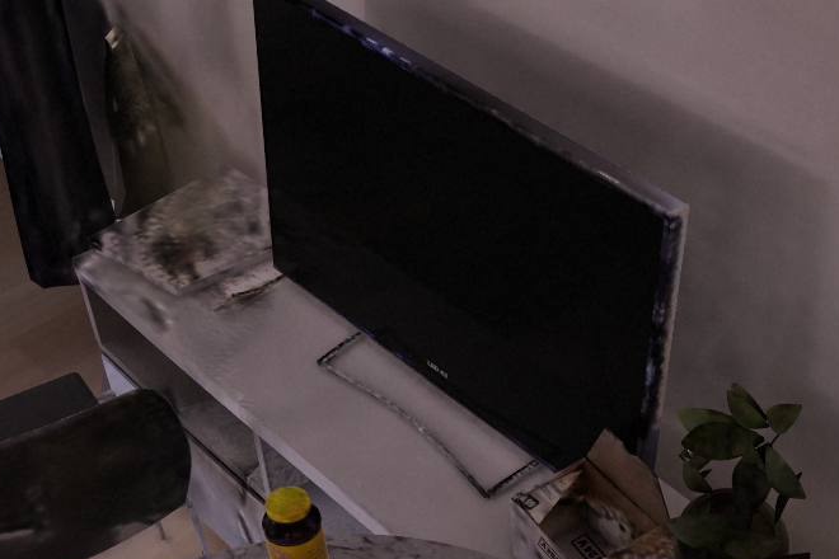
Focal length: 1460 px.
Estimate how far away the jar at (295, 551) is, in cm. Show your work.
Actual span: about 7.9 cm
Opposite edges: (269, 558), (326, 545)
Span in the image = sqrt((326 - 269)^2 + (558 - 545)^2) = 58 px
Distance = focal length * actual span / span in the image = 1460 * 7.9 / 58 = 198.9 cm
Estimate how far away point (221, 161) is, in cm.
326.1
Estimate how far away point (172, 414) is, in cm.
238.5
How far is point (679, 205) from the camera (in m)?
1.953
